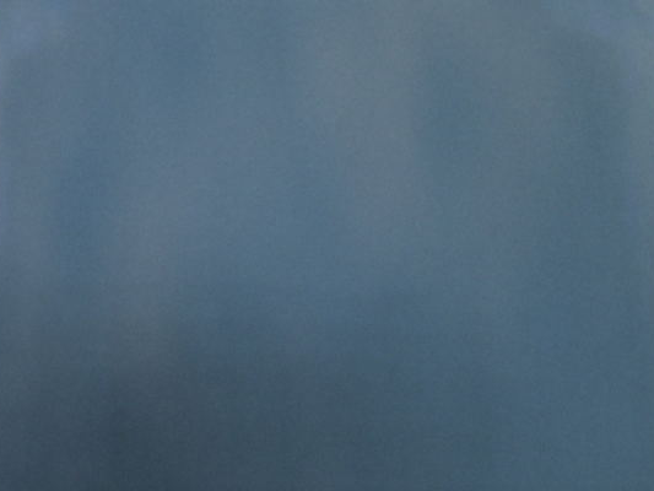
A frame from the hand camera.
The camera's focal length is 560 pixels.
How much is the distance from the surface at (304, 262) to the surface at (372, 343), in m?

Approximately 0.005 metres

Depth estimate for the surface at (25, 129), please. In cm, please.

Approximately 3.1 centimetres

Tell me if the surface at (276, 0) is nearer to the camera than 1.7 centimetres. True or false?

False

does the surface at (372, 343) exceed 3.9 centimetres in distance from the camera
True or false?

False

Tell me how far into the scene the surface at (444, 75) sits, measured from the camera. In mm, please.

Approximately 28 millimetres

